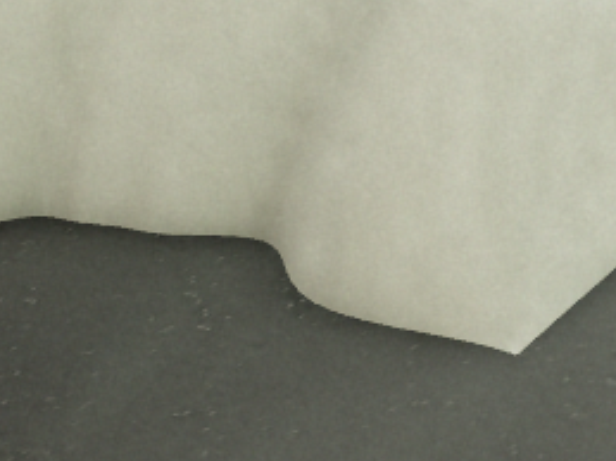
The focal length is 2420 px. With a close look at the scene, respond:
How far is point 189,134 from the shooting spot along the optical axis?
1.622 feet

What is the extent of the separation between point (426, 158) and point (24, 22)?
96 mm

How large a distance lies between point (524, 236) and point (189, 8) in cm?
9.2

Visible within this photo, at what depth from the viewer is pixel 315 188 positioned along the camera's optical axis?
473mm

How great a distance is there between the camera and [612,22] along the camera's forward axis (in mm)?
481

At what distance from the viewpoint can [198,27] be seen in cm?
49.8

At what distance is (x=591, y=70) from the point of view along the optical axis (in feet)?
1.555

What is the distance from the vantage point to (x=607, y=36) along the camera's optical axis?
479mm

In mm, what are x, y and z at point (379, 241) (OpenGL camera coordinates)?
(13, -2, -458)

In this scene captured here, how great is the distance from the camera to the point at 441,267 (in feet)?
1.484

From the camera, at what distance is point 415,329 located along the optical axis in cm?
45.0

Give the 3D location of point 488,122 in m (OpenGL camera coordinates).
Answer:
(0.035, 0.021, -0.464)

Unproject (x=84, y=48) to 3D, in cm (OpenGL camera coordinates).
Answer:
(-4.6, 3.8, -50.5)

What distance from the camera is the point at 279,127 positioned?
490 mm
